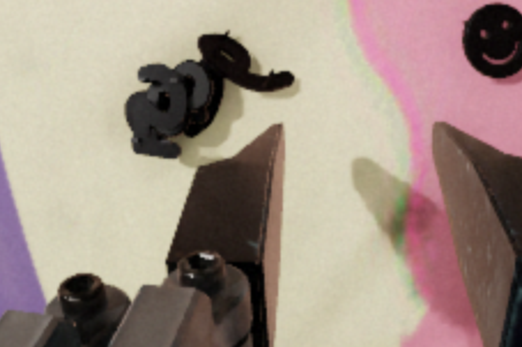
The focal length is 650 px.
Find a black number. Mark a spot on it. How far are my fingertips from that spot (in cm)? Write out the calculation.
Where the fingertips would meet: pixel (358, 135), depth ≈ 13.4 cm
Black number: pixel (238, 70), depth ≈ 14.7 cm
Forward = object depth - fingertip depth = 14.7 - 13.4 = 1.3 cm
Right of the fingertips ≈ -2.6 cm
Down from the fingertips ≈ -1.6 cm
Distance = √(forward² + right² + down²) = √(1.3² + (-2.6)² + (-1.6)²) = 3.3 cm
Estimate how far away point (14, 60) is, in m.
0.16
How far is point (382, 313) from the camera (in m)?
0.17
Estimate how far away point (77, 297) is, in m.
0.07
